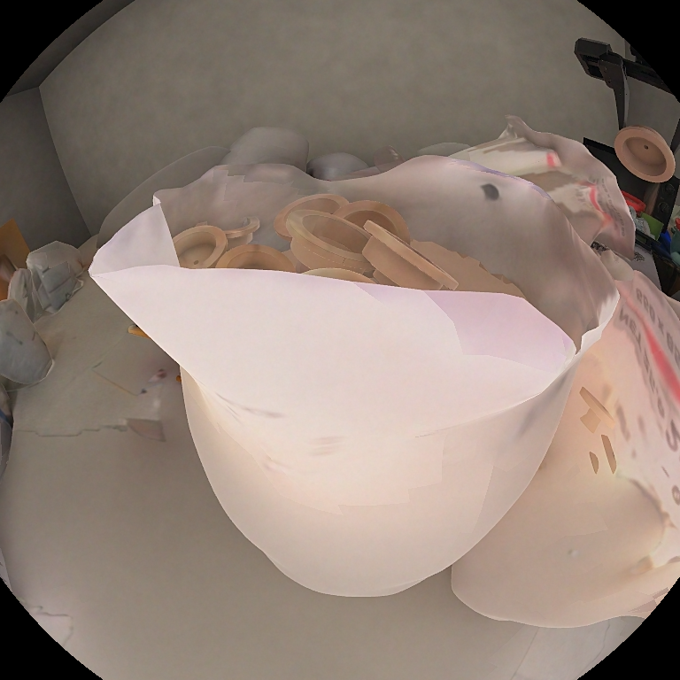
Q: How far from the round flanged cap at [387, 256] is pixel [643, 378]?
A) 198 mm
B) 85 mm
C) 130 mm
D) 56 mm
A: A) 198 mm
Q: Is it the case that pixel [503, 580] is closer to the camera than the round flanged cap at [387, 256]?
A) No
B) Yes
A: A) No
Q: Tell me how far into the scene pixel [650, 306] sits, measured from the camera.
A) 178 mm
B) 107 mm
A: B) 107 mm
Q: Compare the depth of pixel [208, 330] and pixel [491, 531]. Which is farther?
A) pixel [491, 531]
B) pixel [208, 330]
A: A) pixel [491, 531]
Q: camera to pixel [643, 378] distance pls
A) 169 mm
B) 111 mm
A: B) 111 mm
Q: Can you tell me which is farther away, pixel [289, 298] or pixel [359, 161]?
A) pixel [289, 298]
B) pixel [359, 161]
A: B) pixel [359, 161]
